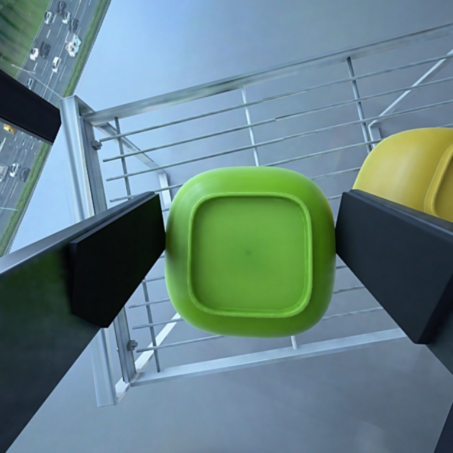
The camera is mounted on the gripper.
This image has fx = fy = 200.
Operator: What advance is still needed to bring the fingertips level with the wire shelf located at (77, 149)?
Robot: 4.6 centimeters
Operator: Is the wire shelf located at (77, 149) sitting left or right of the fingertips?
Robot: left
